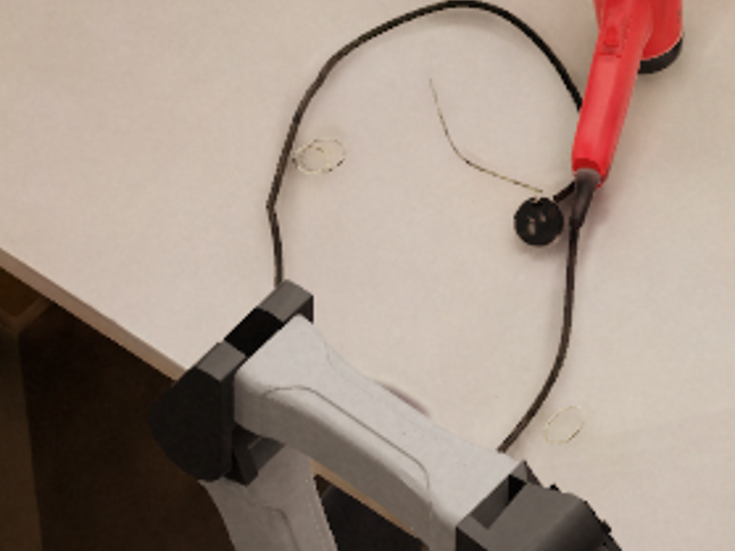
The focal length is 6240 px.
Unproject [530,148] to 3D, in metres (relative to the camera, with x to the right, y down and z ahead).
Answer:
(0.120, -0.093, 4.569)

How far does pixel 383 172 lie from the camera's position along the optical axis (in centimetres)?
455.9

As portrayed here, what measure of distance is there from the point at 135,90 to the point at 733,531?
1.962ft

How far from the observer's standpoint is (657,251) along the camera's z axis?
177.26 inches

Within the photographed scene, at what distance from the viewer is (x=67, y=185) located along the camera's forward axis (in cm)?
456.1

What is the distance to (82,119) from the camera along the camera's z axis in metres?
4.601

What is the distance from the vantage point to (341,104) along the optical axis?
4603mm

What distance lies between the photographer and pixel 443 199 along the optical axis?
454.1 cm

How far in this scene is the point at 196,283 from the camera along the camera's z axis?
14.755 ft

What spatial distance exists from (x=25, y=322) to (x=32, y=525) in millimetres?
248

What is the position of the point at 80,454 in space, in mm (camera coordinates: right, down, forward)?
(-229, 143, 4979)

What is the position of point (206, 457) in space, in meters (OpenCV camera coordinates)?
(-0.101, 0.114, 3.927)

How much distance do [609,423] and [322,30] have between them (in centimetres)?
43.0

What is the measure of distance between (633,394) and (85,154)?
0.460 m

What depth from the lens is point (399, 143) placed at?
457.6 centimetres

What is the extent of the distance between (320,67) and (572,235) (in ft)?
0.872

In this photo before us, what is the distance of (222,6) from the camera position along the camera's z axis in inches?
183.82
